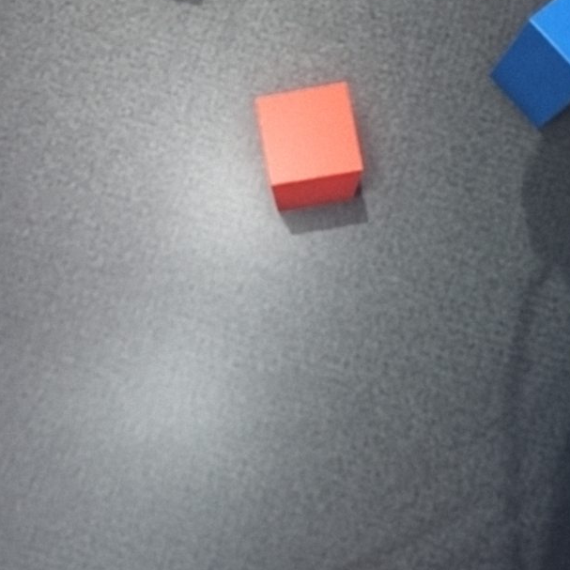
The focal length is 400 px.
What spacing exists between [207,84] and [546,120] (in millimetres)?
132

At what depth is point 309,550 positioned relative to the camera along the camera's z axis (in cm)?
14.3

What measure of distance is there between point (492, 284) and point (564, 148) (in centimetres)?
6.1

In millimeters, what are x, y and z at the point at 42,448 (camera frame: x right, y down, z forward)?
(-90, 61, 153)

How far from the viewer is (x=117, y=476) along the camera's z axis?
0.150 metres

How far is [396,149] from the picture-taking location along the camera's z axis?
156 millimetres

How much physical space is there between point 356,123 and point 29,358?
6.13 inches

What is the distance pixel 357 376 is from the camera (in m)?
0.148

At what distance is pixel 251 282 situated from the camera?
15.4cm

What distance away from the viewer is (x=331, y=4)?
0.164 meters

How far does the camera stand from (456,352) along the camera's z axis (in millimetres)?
147

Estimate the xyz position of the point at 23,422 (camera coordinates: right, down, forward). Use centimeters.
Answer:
(-9.8, 5.2, 15.4)

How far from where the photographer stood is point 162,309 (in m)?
0.155

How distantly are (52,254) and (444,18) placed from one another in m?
0.183
